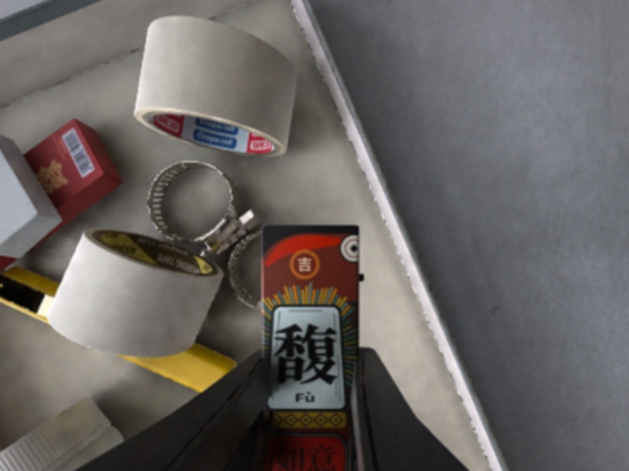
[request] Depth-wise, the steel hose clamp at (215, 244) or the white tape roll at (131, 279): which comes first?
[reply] white tape roll
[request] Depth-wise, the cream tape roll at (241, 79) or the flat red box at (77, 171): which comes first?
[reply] cream tape roll
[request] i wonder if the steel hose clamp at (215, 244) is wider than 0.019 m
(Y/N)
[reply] Y
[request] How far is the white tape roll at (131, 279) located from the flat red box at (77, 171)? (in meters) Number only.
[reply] 0.068
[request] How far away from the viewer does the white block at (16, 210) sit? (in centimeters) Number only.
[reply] 12.7
